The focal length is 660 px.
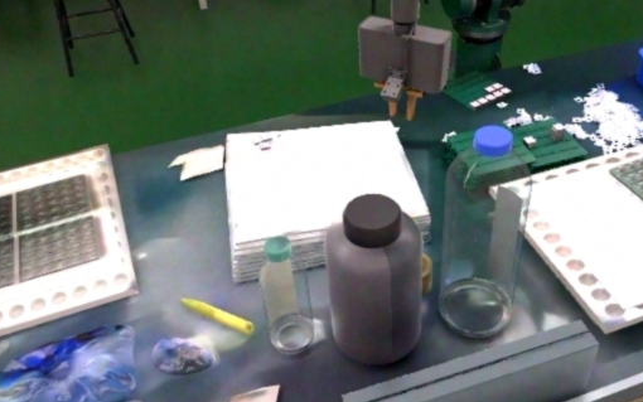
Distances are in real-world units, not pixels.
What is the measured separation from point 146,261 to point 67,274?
11.6 centimetres

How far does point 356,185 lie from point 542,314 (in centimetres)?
34.7

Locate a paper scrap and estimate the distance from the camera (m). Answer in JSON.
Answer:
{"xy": [214, 158], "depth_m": 1.227}

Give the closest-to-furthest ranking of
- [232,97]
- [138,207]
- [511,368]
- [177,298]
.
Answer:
[511,368]
[177,298]
[138,207]
[232,97]

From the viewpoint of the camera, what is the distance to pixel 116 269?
1018 millimetres

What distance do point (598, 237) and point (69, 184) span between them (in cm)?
88.6

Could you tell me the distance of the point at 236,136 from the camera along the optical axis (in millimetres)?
1184

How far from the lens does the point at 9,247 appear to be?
3.521 feet

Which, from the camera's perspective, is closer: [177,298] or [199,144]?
[177,298]

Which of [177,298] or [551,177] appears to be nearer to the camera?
[177,298]

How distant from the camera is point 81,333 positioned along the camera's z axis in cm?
94.8

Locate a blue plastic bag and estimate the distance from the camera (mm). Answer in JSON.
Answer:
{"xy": [46, 391], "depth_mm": 842}

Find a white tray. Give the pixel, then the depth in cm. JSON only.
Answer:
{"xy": [61, 286], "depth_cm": 100.1}

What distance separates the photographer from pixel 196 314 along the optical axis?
957 millimetres

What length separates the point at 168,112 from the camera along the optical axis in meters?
2.797

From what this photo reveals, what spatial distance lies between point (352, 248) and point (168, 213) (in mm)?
474

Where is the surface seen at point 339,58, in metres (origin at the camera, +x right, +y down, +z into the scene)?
(0.085, -0.660, 3.044)

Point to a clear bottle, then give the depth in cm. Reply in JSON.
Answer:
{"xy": [474, 178], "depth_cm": 72.8}

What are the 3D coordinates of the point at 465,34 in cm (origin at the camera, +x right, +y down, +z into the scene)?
(30.8, -35.5, 138.7)

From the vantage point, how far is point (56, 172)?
122.4cm

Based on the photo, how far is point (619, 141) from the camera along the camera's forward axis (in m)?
1.173
